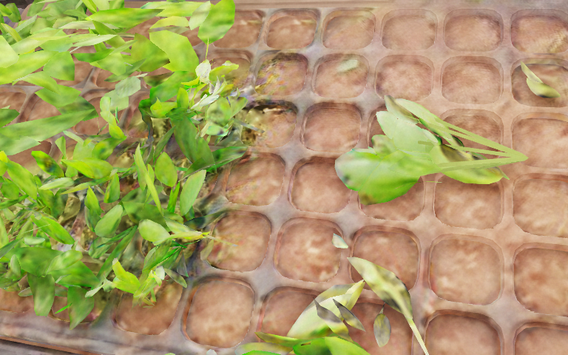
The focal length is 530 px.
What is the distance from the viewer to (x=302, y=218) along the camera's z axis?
1.014 ft

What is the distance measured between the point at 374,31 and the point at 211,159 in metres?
0.150

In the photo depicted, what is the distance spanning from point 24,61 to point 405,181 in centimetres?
24.7

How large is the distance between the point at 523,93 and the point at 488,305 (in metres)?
0.140

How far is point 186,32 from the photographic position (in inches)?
16.17

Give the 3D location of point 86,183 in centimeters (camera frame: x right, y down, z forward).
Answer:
(-10.8, 0.3, 28.7)

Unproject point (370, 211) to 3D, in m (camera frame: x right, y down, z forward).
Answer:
(0.050, 0.020, 0.308)

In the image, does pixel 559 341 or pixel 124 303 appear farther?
pixel 124 303

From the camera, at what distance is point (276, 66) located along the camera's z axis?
1.233ft

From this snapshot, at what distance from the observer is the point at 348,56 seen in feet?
1.203

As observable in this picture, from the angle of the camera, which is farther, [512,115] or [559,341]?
[512,115]

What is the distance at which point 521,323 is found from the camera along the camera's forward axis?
0.852 feet

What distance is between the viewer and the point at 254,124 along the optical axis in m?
0.353

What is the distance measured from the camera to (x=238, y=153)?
332 millimetres

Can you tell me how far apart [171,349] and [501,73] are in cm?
26.0

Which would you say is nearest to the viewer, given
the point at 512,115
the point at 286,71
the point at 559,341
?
the point at 559,341

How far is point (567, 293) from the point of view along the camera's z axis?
0.871ft
